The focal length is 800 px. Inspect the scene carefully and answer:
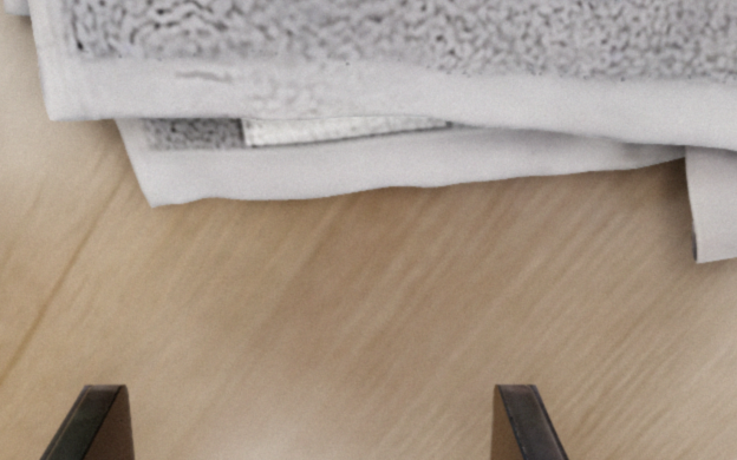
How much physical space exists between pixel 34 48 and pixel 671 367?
16.6 centimetres

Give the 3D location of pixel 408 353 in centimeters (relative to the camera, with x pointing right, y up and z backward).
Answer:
(1.0, -3.0, -19.7)

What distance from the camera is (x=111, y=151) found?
0.18 metres

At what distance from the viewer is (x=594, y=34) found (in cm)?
15.3

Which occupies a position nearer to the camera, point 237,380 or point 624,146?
point 624,146

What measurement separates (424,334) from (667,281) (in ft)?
0.19

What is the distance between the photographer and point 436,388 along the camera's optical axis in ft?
0.66

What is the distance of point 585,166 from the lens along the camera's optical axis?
0.18m

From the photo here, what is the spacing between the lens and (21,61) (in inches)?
6.75

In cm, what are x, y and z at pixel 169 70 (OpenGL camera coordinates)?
(-3.9, 3.1, -15.4)

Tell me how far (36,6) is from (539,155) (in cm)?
10.7

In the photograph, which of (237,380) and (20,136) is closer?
(20,136)

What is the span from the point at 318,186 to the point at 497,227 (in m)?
0.04

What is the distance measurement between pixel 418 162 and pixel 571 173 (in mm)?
35

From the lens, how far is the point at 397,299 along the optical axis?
19.2cm

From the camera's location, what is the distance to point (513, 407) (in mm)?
136

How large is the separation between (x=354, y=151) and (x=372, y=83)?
0.02m

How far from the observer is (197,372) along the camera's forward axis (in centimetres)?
19.7

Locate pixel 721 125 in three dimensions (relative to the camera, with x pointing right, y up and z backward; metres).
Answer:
(0.068, 0.020, -0.156)

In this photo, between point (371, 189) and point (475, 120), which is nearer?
point (475, 120)

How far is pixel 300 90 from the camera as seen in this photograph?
0.15m
